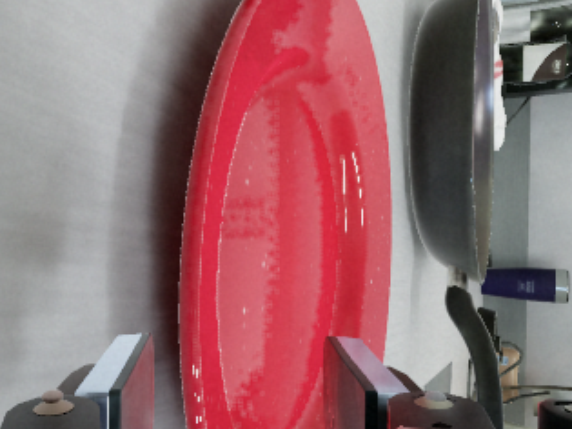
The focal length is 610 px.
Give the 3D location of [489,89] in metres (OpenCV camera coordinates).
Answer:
(0.246, -0.152, 0.771)

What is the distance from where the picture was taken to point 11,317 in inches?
5.00

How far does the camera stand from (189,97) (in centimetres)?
19.7

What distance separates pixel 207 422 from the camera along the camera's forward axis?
16.2 centimetres

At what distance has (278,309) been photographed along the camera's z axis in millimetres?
264

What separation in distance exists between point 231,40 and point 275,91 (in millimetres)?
89

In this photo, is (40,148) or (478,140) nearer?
(40,148)

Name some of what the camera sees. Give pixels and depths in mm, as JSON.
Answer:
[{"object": "wine bottle", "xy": [532, 62], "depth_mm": 1218}, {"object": "dark blue flask", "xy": [505, 280], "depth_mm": 1453}, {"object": "black frying pan", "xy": [453, 219], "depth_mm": 536}]

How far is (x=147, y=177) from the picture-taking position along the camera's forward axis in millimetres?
175

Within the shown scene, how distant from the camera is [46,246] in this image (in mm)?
137

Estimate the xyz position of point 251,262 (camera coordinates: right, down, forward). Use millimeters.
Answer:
(-14, 19, 237)

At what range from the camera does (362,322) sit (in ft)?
1.179

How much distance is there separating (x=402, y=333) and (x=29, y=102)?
475mm

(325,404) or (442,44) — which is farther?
(442,44)

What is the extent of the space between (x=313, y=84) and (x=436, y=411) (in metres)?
0.234

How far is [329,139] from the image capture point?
1.087ft

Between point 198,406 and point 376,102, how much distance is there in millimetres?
236

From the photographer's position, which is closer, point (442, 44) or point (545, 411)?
point (545, 411)
